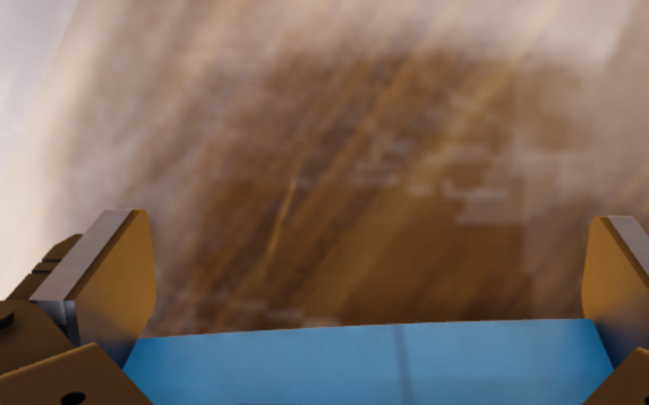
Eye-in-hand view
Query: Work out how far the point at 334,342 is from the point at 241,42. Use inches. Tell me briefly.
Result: The distance is about 2.5in.
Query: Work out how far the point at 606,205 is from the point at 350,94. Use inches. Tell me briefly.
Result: The distance is about 2.5in.
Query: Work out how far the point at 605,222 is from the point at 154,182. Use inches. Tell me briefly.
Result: The distance is about 3.8in.
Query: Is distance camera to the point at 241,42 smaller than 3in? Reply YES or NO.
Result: NO
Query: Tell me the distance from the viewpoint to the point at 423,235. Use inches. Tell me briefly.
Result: The point at 423,235 sits about 6.7in away.
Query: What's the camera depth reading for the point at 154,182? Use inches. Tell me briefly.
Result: The camera is 6.8in from the point at 154,182.
